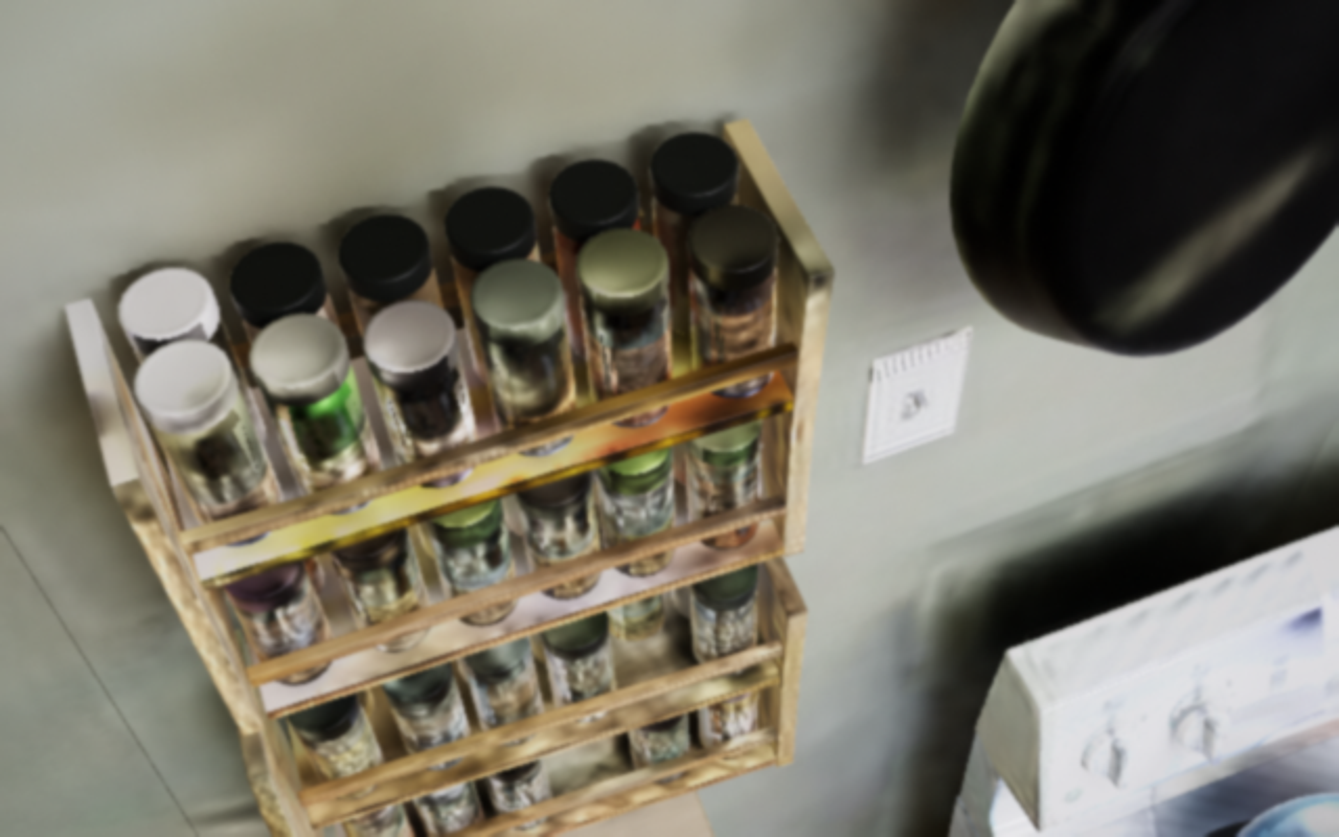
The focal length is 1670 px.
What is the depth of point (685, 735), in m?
1.104
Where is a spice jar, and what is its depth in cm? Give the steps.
Location: (524, 314)
Edges: (481, 350), (566, 332)
Size in pixels = √((566 - 481)² + (350 - 332)²) = 87 px
True size ≈ 3.9 cm
Depth = focal length × true size / size in pixels = 1670 × 3.9 / 87 = 74.9 cm
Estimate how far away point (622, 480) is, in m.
0.832
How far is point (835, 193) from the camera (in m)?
0.882
